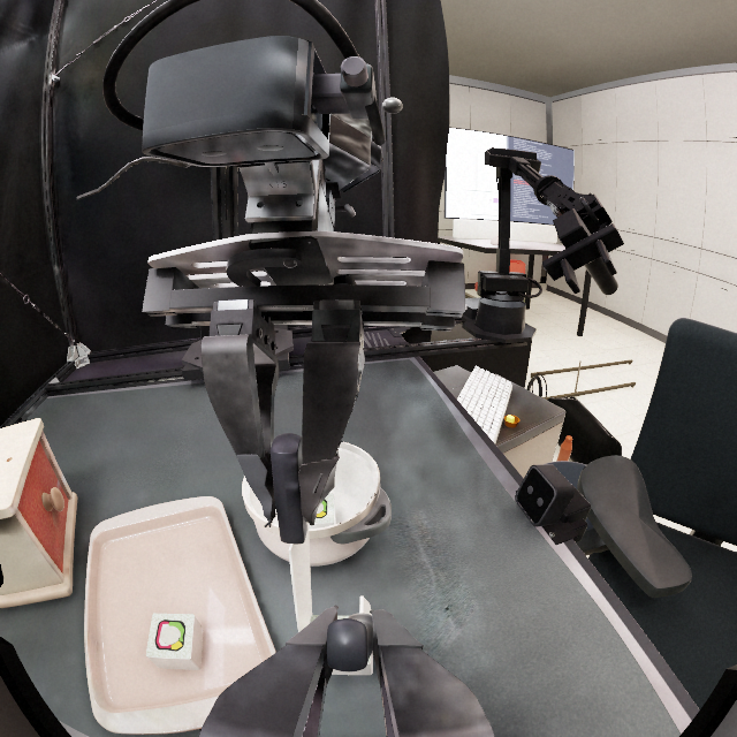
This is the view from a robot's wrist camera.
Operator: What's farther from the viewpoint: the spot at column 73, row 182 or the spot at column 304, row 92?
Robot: The more distant is the spot at column 73, row 182.
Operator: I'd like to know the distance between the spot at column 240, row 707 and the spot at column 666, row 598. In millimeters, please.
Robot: Close to 646 millimeters.
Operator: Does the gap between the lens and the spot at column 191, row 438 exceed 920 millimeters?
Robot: No
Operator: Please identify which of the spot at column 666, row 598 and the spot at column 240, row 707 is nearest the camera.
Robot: Should be the spot at column 240, row 707.
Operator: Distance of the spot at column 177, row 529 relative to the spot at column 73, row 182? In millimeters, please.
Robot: That's roughly 765 millimeters.
